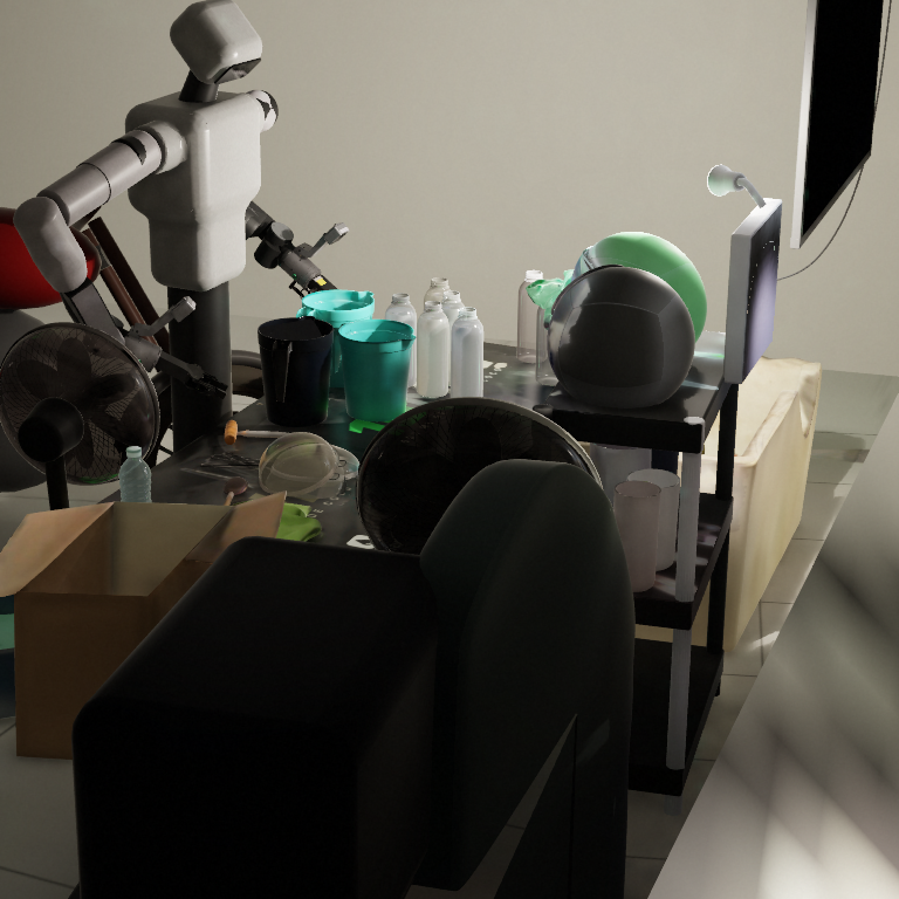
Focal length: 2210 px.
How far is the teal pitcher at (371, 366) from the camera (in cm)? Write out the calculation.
Real size ≈ 22.2 cm
Edge pixels: (367, 421), (376, 319)
Size in pixels = sqrt((376 - 367)^2 + (421 - 319)^2) = 102 px
Depth = focal length * real size / size in pixels = 2210 * 22.2 / 102 = 481.0 cm
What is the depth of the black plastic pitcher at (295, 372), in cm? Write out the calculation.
Real size ≈ 23.5 cm
Edge pixels: (295, 317), (295, 427)
Size in pixels = 427 - 317 = 110 px
Depth = focal length * real size / size in pixels = 2210 * 23.5 / 110 = 472.1 cm
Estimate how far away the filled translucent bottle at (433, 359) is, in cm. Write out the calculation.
Real size ≈ 20.3 cm
Edge pixels: (433, 301), (433, 397)
Size in pixels = 397 - 301 = 96 px
Depth = focal length * real size / size in pixels = 2210 * 20.3 / 96 = 467.3 cm
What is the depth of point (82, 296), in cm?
424.4
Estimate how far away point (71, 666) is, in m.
3.229
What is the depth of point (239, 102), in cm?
452.9
